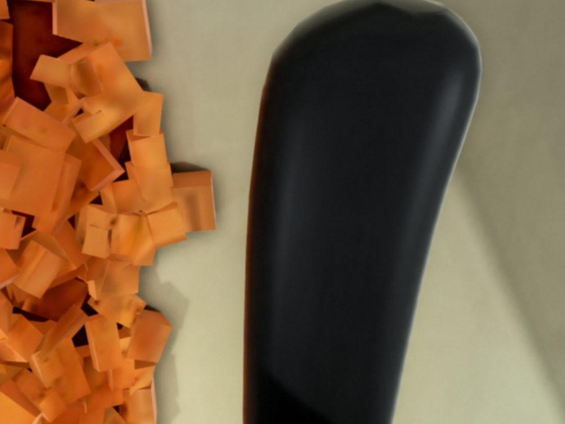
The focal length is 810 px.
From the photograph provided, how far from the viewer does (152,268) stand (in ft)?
0.480

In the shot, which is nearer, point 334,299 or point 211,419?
point 334,299

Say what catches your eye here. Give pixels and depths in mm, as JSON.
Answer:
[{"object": "black handled kitchen knife", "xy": [363, 132], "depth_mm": 64}, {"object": "carrot cube", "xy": [126, 36], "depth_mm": 121}]

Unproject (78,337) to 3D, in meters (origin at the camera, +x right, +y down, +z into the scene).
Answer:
(-0.037, 0.023, 0.149)

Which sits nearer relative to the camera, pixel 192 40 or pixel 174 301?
pixel 192 40

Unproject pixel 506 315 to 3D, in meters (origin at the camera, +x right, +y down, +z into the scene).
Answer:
(0.044, 0.020, 0.159)

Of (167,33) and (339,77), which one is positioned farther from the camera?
(167,33)

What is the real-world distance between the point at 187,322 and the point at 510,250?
0.205 ft

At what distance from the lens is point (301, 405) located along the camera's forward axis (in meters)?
0.079

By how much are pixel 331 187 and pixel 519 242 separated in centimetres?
9.4

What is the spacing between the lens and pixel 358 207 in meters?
0.067

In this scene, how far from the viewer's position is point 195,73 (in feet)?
0.429

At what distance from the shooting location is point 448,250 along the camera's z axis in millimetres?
151

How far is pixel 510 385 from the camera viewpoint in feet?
0.549

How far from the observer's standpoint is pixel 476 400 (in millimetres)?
168

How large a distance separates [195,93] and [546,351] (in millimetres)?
89

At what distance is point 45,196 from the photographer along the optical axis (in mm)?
120

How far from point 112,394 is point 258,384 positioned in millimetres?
77
